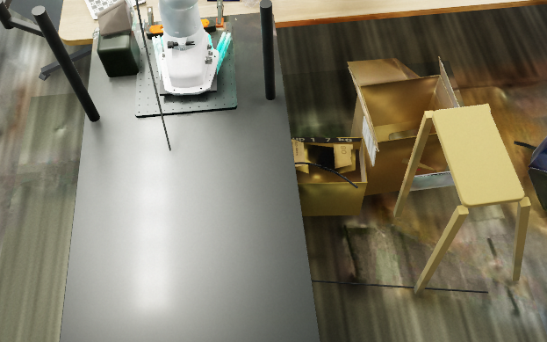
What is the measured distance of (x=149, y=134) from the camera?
1.588 m

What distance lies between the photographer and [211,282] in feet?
4.483

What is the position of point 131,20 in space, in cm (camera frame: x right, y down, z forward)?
(-43.1, -45.5, 162.5)

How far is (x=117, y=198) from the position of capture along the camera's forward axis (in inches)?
58.60

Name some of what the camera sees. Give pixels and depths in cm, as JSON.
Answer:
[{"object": "dark green box", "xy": [113, 53], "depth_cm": 160.0}, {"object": "clear plastic water bottle", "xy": [251, 0], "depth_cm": 192.9}]

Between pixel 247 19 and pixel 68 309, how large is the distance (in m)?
1.045

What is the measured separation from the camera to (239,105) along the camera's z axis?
5.355ft

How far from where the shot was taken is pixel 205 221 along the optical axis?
1.448 m

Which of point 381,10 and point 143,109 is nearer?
point 143,109

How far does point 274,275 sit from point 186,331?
245 millimetres

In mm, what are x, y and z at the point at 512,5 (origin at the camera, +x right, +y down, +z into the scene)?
(884, -611, 1967)

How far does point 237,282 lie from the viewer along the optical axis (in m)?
1.365

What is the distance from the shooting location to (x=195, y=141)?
1.572 meters

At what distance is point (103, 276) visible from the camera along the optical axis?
1381 mm

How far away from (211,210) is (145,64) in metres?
0.557

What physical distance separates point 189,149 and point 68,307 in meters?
0.513

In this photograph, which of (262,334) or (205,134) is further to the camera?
(205,134)

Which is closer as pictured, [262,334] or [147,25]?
[262,334]
